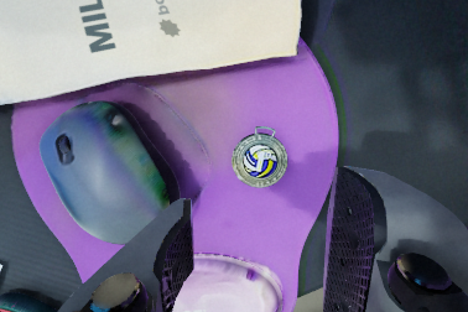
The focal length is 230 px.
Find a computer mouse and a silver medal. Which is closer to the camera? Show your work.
Computer mouse: at (128, 166), depth ≈ 12.6 cm
Silver medal: at (254, 159), depth ≈ 15.0 cm
Comparison: 12.6 < 15.0
Answer: computer mouse
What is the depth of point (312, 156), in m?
0.15
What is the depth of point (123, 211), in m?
0.12
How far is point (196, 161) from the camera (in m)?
0.15
